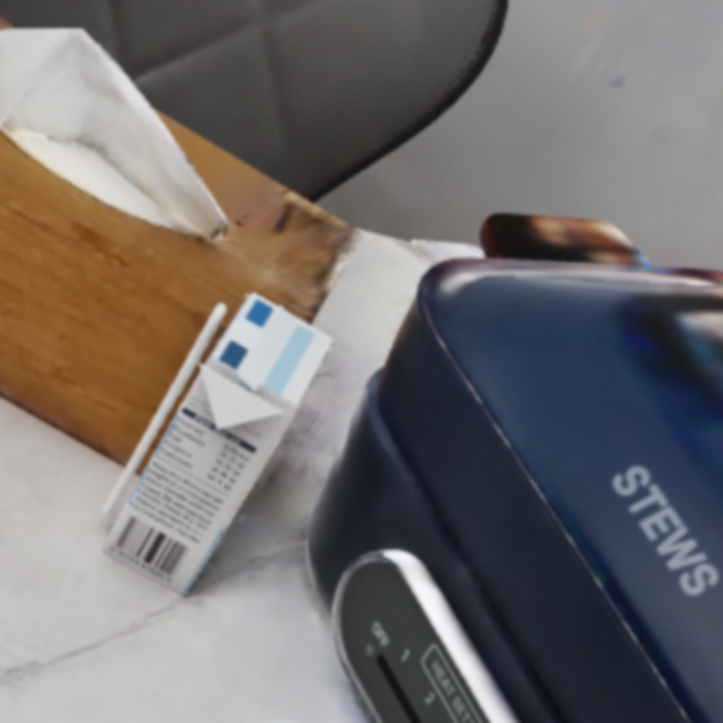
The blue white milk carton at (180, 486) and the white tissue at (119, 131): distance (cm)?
16.2 cm
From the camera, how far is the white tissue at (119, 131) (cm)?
83.9 cm
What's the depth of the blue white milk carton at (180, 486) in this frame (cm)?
77.5 cm
